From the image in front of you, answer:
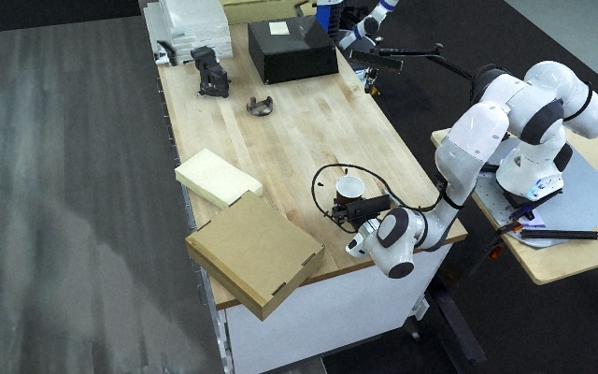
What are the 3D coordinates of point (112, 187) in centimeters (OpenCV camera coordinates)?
(-108.0, 0.3, 256.5)

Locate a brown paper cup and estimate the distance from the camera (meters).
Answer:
[348, 190], 1.416 meters

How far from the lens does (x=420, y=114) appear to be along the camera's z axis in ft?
10.36

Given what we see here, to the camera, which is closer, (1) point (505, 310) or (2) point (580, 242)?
(2) point (580, 242)

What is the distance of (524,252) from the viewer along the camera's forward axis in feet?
4.51

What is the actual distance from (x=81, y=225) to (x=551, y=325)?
2457 millimetres

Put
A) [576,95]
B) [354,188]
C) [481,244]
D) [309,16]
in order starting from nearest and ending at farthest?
[576,95], [354,188], [309,16], [481,244]

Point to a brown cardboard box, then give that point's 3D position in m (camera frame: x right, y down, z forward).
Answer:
(225, 250), at (-0.202, 0.173, 1.217)

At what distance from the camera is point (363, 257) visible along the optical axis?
4.201 feet

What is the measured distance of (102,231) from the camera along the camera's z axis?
2.37 meters

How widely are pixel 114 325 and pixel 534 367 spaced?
6.350 feet

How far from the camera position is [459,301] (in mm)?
2218

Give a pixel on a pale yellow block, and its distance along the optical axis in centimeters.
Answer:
(215, 188), 140.2 centimeters

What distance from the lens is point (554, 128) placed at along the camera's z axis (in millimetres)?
971

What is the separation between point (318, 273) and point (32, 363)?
1.45 m

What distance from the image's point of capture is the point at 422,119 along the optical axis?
3125mm

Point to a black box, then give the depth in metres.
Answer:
[287, 47], 1.780 metres

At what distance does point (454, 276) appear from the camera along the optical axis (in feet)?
7.58

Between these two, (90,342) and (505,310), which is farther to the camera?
(505,310)

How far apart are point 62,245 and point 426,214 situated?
1.94 meters

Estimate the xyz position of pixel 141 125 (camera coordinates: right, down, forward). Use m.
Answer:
(-1.037, -0.403, 2.916)
